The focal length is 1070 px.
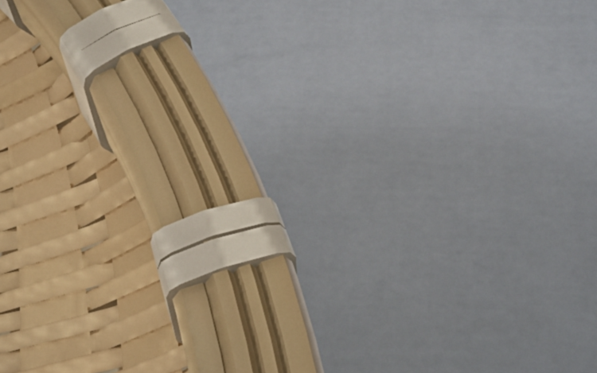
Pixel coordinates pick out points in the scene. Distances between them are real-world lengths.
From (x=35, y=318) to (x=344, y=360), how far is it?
17.2 cm

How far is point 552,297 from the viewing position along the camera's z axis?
32.1 cm

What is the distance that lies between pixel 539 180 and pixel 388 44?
0.076 meters

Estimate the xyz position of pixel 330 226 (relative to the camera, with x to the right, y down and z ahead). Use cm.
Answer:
(1.0, 1.3, 34.3)

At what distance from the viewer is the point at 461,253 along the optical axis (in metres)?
0.332

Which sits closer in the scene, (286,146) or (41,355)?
(41,355)

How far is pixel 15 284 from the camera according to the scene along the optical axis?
0.162 metres

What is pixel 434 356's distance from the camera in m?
0.316

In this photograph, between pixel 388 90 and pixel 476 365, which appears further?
pixel 388 90

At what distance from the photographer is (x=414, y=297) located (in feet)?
1.071

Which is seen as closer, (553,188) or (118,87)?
(118,87)

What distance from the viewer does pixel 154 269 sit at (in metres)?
0.138

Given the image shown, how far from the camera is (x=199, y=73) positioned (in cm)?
11.5

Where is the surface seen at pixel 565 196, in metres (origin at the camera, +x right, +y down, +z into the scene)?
(0.085, 0.003, 0.338)

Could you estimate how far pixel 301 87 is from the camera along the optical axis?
0.373m

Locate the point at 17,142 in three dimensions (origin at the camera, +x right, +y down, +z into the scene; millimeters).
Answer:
(-42, -7, 161)

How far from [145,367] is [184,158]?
0.042 meters

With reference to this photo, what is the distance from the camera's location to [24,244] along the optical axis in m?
0.161

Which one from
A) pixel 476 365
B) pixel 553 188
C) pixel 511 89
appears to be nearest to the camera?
pixel 476 365

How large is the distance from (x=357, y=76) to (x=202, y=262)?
27.7cm

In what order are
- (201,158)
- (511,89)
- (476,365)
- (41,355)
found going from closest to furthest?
(201,158) < (41,355) < (476,365) < (511,89)

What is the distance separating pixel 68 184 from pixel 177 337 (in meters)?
0.051
